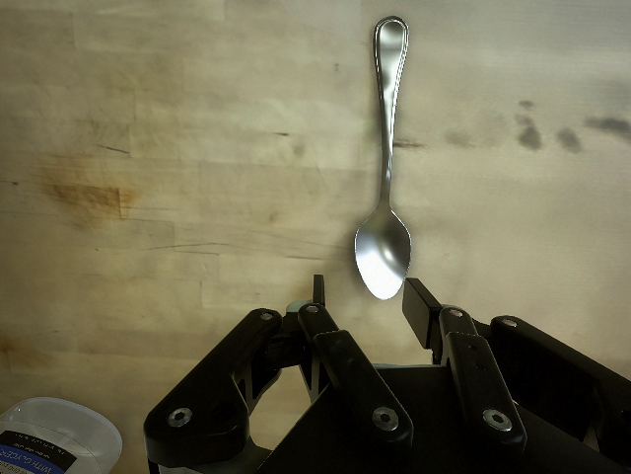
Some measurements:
Which is closer: pixel (212, 424), the spoon @ (392, 256)?
=> pixel (212, 424)
Camera distance of pixel (241, 326) (m)?
=> about 0.106 metres
How far does the camera sit from pixel (542, 336) (m)?
=> about 0.106 metres
How much distance lies between pixel (380, 410) and the spoon @ (392, 256), point to point (m)?
=> about 0.159 metres
Check whether the distance from the camera to pixel (380, 410) is below 0.03 metres. Answer yes or no.
=> no
Okay, pixel (199, 367) versus pixel (35, 445): which one's closer to the camera?
=> pixel (199, 367)
In this image, is pixel (459, 321) over 0.05 metres away from the camera? Answer yes or no.
=> yes
What is the direct line distance between pixel (199, 367) and pixel (459, 321) (m)?
=> about 0.095 metres
